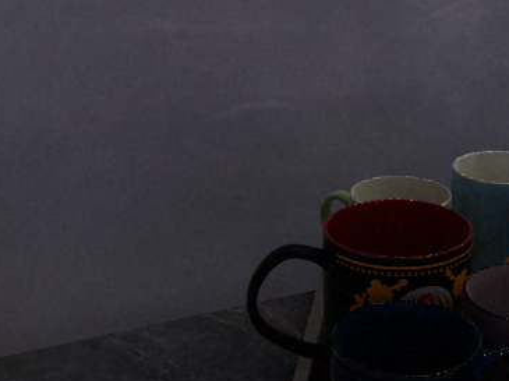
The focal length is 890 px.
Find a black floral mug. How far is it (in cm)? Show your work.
Position in the image: (405, 264)
Endpoints: (268, 340), (467, 220)
Apparent size = √((467 - 268)² + (340 - 220)²) = 232 px
Real size ≈ 16.0 cm
Depth = focal length · real size / apparent size = 890 · 16.0 / 232 = 61.4 cm
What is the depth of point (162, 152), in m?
0.74
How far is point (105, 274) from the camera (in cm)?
74.2
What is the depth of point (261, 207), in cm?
79.4
